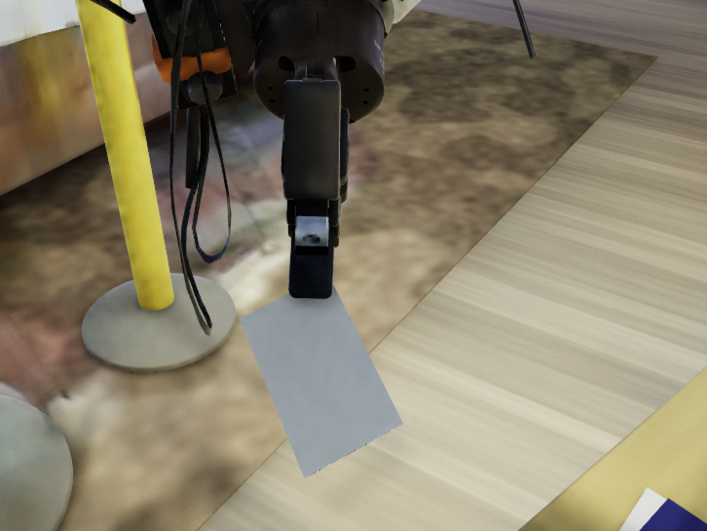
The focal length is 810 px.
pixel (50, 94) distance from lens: 2.12 m
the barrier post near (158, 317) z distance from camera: 1.80 m
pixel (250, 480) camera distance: 1.51 m
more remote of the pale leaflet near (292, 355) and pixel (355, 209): Pixel (355, 209)
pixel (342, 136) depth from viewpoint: 0.43 m
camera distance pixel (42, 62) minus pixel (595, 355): 0.27 m
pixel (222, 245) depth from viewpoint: 2.15 m
